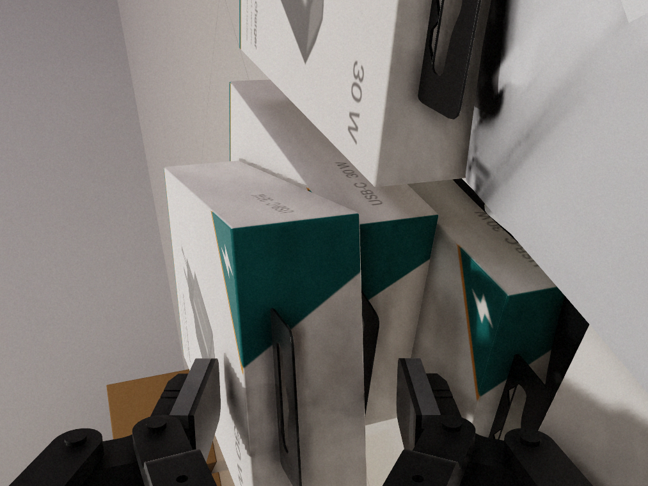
**Need depth of the spot at 537,59 from the camera. Reply in plain English.**
127 mm.

**Of the two, the spot at 646,39 and the spot at 407,307, which one is farther back? Reply in plain English.**
The spot at 407,307 is further away.

**Which is the far one, the spot at 362,410 or the spot at 187,174? Reply in plain English.**
The spot at 187,174 sits farther back.

**What is the true 3D distance from the spot at 427,55 to the spot at 187,174? Reply in plain English.**
~147 mm

**How far from the camera would you say the spot at 251,302 is? Reply in plain English.**
The spot at 251,302 sits about 173 mm away.

